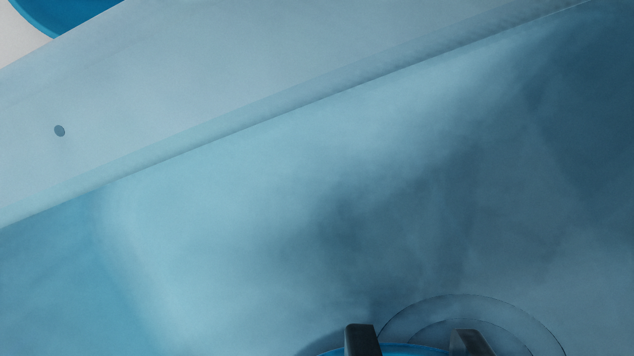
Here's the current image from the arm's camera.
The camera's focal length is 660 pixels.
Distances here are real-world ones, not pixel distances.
Q: How far apart, point to point, are the point at 605,16 and the point at 548,247? Use a full sentence.
A: A string stretched from the point at 605,16 to the point at 548,247 would measure 58 mm.
Q: Measure the straight-line distance from the point at 597,309 to the point at 330,180. Use a full sentence.
A: The real-world distance between the point at 597,309 and the point at 330,180 is approximately 76 mm.
Q: For this image, determine the depth of the point at 605,16. Use a full sentence.
A: From where the picture was taken, the point at 605,16 is about 141 mm away.
